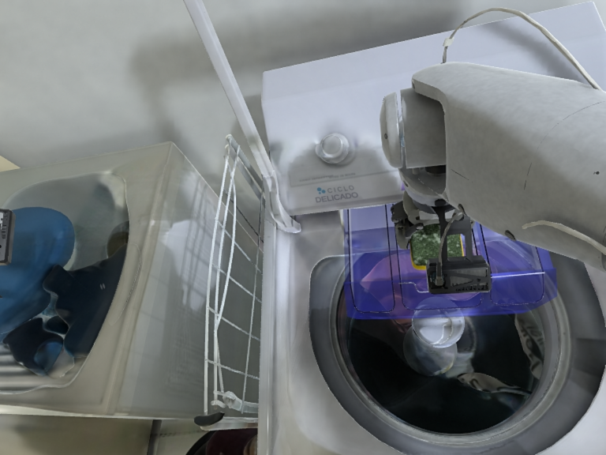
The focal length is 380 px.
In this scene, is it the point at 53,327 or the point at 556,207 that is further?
the point at 53,327

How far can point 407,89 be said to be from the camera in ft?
1.150

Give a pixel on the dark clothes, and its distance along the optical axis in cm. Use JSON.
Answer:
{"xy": [84, 304], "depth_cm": 71.2}

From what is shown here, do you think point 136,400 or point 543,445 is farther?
point 136,400

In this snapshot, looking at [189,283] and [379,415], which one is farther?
[189,283]

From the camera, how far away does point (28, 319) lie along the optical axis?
28.75 inches

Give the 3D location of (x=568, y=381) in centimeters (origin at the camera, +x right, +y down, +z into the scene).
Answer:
(38.0, 22.0, 54.5)

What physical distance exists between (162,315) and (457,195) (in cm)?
60.5

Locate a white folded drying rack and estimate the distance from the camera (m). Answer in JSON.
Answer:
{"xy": [211, 419], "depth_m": 0.419}

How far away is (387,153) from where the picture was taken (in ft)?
1.172

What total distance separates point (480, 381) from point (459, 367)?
4.14 inches

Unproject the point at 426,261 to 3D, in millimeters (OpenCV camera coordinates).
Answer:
(180, 49, 554)

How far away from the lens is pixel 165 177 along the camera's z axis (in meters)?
0.777

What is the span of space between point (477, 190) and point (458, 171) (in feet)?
0.072

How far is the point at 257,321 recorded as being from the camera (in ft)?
3.955

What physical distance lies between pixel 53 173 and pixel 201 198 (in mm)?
340

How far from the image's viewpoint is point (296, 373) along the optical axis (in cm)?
57.5

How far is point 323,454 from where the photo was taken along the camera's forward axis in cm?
50.7

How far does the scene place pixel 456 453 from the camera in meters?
0.543
